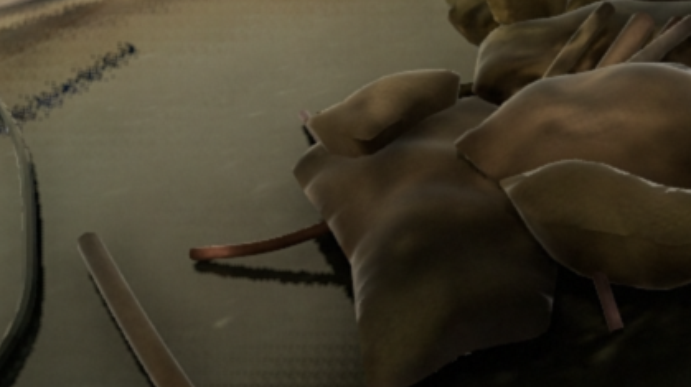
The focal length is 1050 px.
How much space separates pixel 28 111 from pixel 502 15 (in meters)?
0.14

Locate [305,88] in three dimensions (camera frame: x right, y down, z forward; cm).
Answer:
(-0.9, -2.6, 26.5)

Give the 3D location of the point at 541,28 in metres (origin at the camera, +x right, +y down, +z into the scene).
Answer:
(0.039, -0.033, 0.210)

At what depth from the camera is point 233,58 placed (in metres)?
0.30

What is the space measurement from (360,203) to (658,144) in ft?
0.17

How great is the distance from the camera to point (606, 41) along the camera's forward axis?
19.8 cm

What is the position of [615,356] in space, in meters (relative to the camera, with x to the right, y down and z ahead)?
(0.037, 0.022, 0.141)

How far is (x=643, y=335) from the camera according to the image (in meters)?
0.14

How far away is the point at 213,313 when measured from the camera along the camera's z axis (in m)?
0.18

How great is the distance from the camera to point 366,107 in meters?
0.19

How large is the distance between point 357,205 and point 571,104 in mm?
39

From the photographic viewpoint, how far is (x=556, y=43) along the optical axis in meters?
0.20

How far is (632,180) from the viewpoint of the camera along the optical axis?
0.15 m

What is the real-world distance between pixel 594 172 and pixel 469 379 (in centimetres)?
3.5

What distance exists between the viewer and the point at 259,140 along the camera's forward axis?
24.1 centimetres

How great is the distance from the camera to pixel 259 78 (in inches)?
11.00
